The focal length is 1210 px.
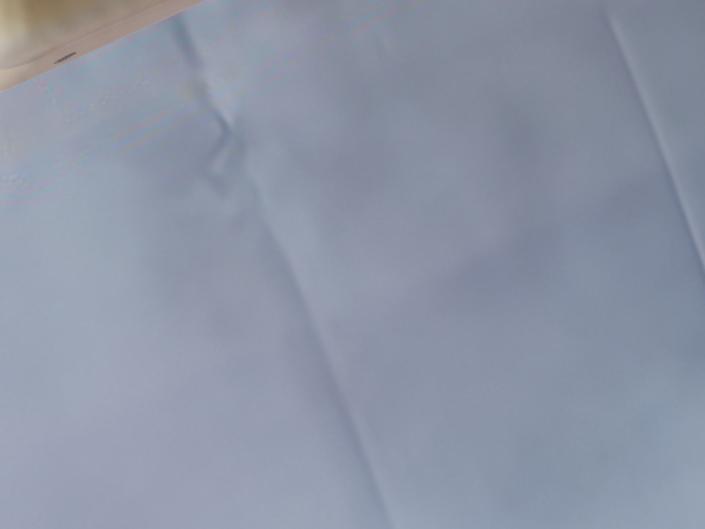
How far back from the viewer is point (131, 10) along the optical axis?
217mm

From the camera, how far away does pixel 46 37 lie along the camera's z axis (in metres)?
0.207

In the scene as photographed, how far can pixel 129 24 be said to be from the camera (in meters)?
0.227

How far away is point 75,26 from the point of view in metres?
0.210

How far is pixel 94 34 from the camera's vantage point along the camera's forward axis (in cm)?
21.6
